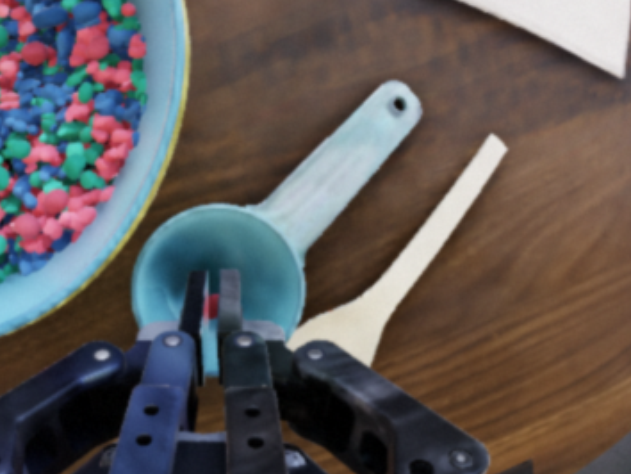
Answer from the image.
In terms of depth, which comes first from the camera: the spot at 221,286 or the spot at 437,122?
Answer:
spot at 221,286
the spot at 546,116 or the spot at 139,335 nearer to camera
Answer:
spot at 139,335
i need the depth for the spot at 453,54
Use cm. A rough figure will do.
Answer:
22
